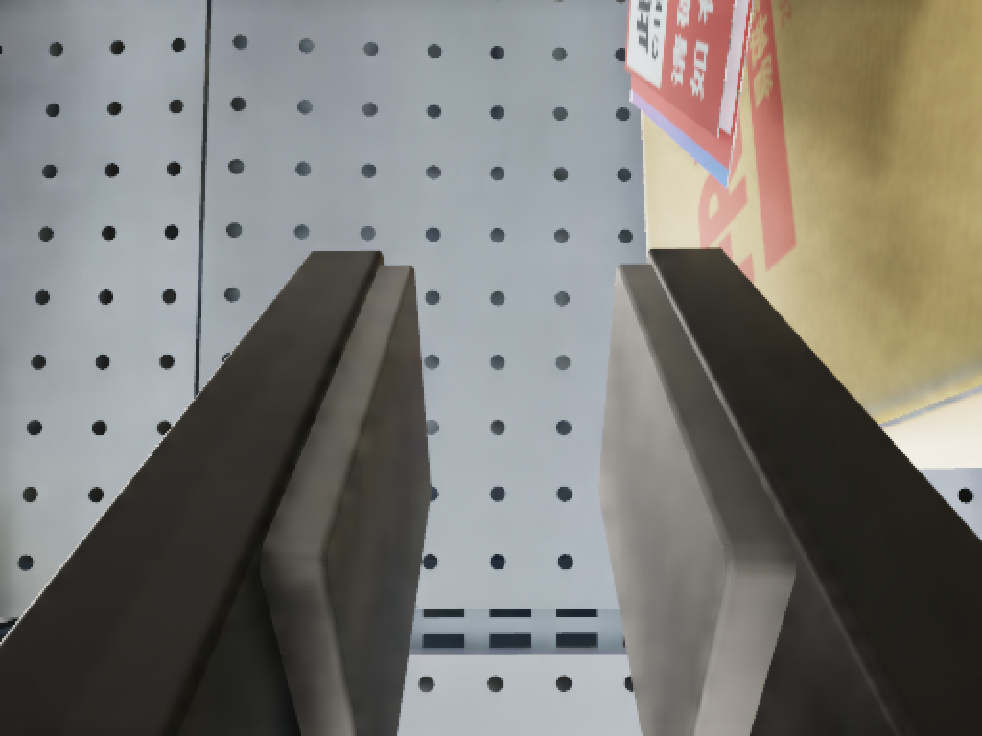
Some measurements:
1. is point column 850, row 66 more right than the gripper fingers
Return a boolean.
True
2. How far must I push the gripper forward so the fingertips line up with point column 854, row 135? Use millimetres.
Still 46 millimetres.
3. Ignoring left-right and up-down, how far ahead of the fingers along the approach axis is point column 676, row 92? Use millimetres.
Approx. 32 millimetres.
4. What left-right and up-down translation of the end effector aligns it with point column 676, row 92, leaving depth alone? Use millimetres.
Just 20 millimetres to the right and 23 millimetres up.
5. distance left right from fingers to point column 854, row 135? Use millimetres.
Approximately 50 millimetres to the right.
6. how much further does the gripper need to advance to be level with point column 850, row 66
Use millimetres.
Looks like 52 millimetres.
